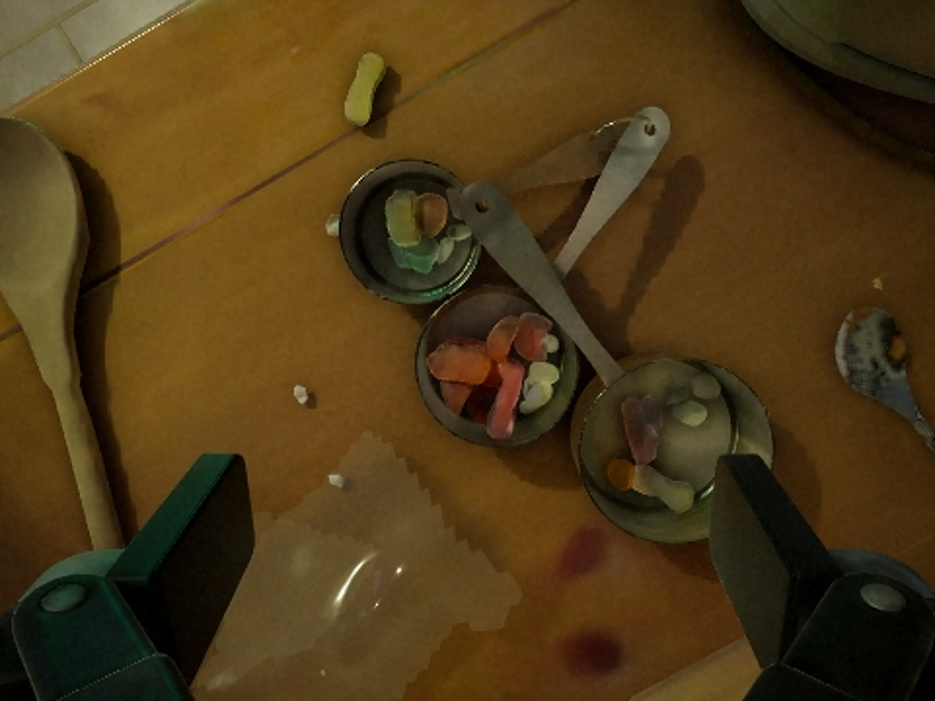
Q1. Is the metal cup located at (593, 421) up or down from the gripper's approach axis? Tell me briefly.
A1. Move the gripper down.

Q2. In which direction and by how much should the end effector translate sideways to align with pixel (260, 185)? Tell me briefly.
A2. Close to 10.4 cm left.

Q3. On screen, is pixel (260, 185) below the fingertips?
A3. No.

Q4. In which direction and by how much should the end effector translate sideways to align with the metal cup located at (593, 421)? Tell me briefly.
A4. Close to 5.0 cm right.

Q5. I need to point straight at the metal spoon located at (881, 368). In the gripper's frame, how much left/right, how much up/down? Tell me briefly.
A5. Move 18.9 cm right and 5.8 cm down.

